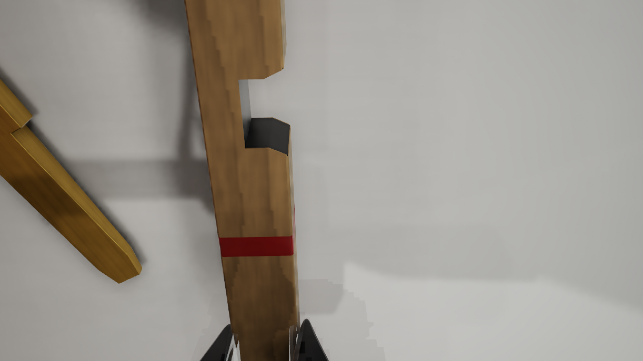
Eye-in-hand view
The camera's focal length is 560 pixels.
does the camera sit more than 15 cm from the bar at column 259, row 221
No
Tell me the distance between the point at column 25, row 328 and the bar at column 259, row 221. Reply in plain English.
That's roughly 11.0 cm.
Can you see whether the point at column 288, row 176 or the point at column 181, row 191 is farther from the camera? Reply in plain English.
Farther: the point at column 181, row 191
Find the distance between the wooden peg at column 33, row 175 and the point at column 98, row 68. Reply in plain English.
About 2.9 cm, straight-line.
